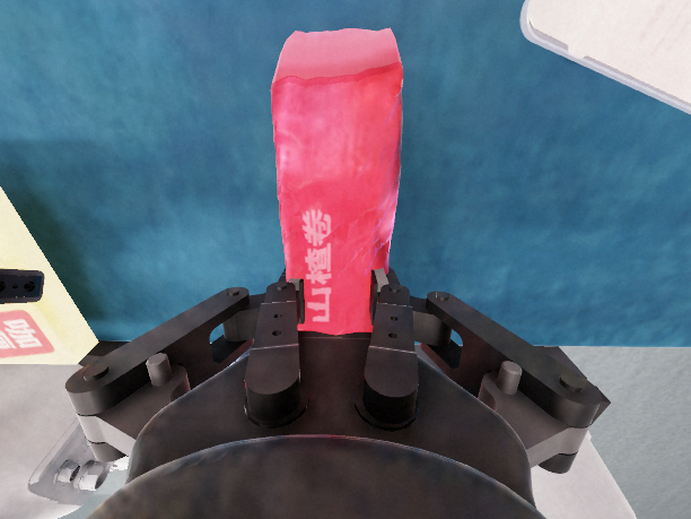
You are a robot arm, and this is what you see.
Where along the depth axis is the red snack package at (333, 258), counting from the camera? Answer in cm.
12.4 cm.
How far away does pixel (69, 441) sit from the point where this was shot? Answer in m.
0.240 m.
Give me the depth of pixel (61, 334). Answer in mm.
208 mm.
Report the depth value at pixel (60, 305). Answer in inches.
8.2 in.
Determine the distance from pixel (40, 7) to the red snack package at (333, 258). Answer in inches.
8.7 in.
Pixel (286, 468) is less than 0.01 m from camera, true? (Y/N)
N.
